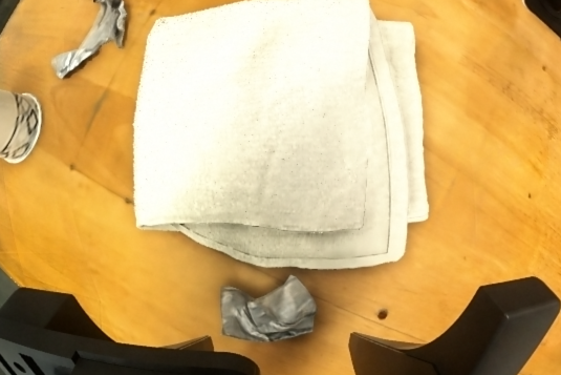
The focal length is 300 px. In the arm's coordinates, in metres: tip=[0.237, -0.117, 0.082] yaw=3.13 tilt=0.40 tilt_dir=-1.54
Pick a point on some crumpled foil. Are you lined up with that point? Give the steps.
Crumpled foil: at (279, 311)
Where the gripper would land: (281, 307)
Offset right in the picture: about -0.002 m
Offset up in the picture: about -0.003 m
Picture right, in the arm's axes = (cos(yaw), sin(yaw)) = (cos(3.13), sin(3.13)) = (-1.000, 0.012)
Picture up, in the arm's axes = (-sin(yaw), cos(yaw)) = (-0.012, -1.000)
Move = offset right * picture right + offset up * picture up = -0.002 * (-1.000, 0.012) + (-0.003) * (-0.012, -1.000) = (0.002, 0.003) m
Goal = tip + move = (0.237, -0.117) + (0.002, 0.003) = (0.239, -0.114) m
Distance to move = sqrt(0.002^2 + 0.003^2) = 0.004 m
Lined up (within 0.02 m)? 0.004 < 0.02, so yes
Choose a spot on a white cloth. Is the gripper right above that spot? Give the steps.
White cloth: at (253, 118)
Where the gripper would land: (281, 307)
Offset right in the picture: about -0.018 m
Offset up in the picture: about 0.133 m
Picture right, in the arm's axes = (cos(yaw), sin(yaw)) = (cos(3.13), sin(3.13)) = (-1.000, 0.012)
Picture up, in the arm's axes = (-sin(yaw), cos(yaw)) = (-0.012, -1.000)
Move = offset right * picture right + offset up * picture up = -0.018 * (-1.000, 0.012) + 0.133 * (-0.012, -1.000) = (0.016, -0.133) m
Goal = tip + move = (0.237, -0.117) + (0.016, -0.133) = (0.253, -0.250) m
Distance to move = sqrt(0.016^2 + (-0.133)^2) = 0.134 m
Lined up (within 0.02 m)? 0.134 >= 0.02, so no
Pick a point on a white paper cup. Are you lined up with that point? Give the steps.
White paper cup: at (9, 129)
Where the gripper would land: (281, 307)
Offset right in the picture: about -0.235 m
Offset up in the picture: about 0.145 m
Picture right, in the arm's axes = (cos(yaw), sin(yaw)) = (cos(3.13), sin(3.13)) = (-1.000, 0.012)
Picture up, in the arm's axes = (-sin(yaw), cos(yaw)) = (-0.012, -1.000)
Move = offset right * picture right + offset up * picture up = -0.235 * (-1.000, 0.012) + 0.145 * (-0.012, -1.000) = (0.233, -0.148) m
Goal = tip + move = (0.237, -0.117) + (0.233, -0.148) = (0.470, -0.265) m
Distance to move = sqrt(0.233^2 + (-0.148)^2) = 0.276 m
Lined up (within 0.02 m)? 0.276 >= 0.02, so no
